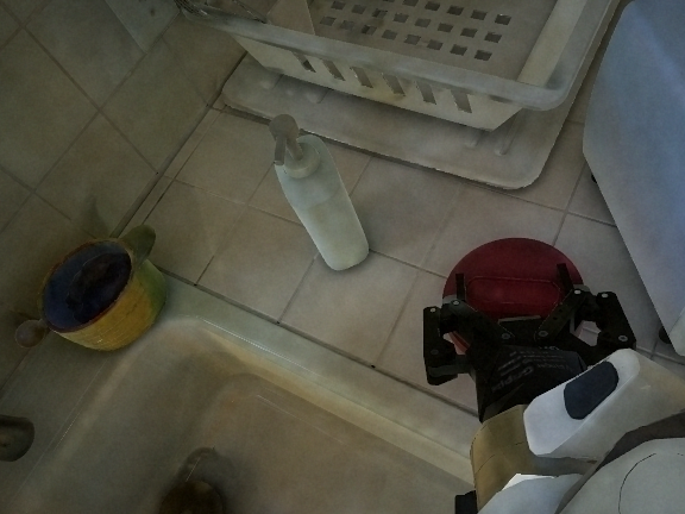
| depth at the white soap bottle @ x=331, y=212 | 48.5 cm. |
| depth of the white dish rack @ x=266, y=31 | 57.4 cm. |
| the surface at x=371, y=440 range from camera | 67.3 cm. |
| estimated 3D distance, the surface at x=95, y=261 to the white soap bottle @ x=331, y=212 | 25.4 cm. |
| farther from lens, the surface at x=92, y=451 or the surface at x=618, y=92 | The surface at x=92, y=451. |
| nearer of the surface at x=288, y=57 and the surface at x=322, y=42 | The surface at x=322, y=42. |
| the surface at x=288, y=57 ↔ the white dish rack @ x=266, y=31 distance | 7.2 cm. |
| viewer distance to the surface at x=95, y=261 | 56.7 cm. |
